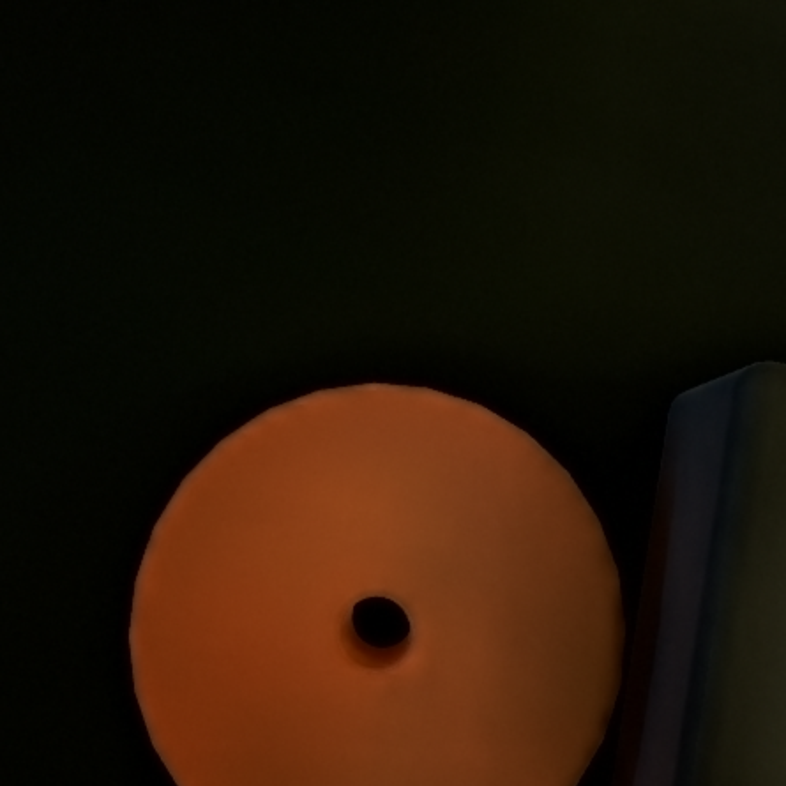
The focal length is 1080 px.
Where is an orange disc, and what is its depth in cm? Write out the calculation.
Position in the image: (479, 774)
Endpoints: (143, 557), (610, 713)
Span in pixels = √((610 − 143)² + (713 − 557)²) = 492 px
Physical span ≈ 3.5 cm
Distance from the camera = focal length × physical span / span in pixels = 1080 × 3.5 / 492 = 7.7 cm
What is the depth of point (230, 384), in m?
0.090
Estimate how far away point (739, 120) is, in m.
0.091
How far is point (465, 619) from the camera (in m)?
0.077
